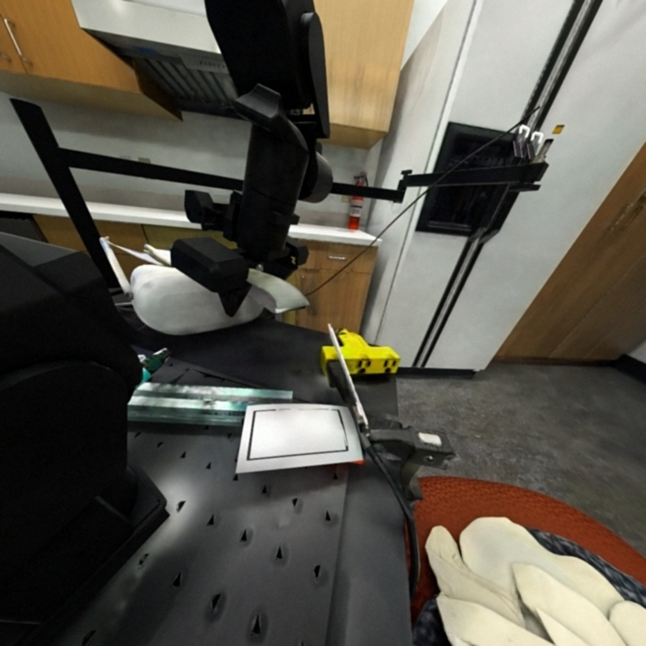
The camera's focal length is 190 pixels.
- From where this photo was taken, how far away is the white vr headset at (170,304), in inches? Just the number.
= 9.9
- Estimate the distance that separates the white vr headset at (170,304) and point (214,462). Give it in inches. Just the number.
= 8.0
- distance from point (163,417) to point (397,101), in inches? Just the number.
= 66.9
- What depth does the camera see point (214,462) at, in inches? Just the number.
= 6.2
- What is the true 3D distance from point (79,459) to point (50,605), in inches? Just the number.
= 3.2
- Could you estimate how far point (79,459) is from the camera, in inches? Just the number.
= 2.8
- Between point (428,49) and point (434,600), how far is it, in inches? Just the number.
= 65.3
